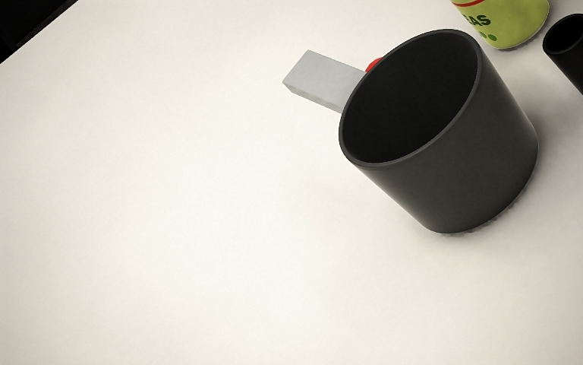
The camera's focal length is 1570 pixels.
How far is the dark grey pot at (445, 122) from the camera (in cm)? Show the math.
Actual size ≈ 8.9 cm
Edge pixels: (359, 169), (488, 59)
Size in pixels = √((488 − 359)² + (169 − 59)²) = 170 px
Depth = focal length × actual size ÷ size in pixels = 1570 × 8.9 ÷ 170 = 82.2 cm
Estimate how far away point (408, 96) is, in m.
0.890
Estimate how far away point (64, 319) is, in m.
1.056
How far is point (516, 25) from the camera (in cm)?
91.4
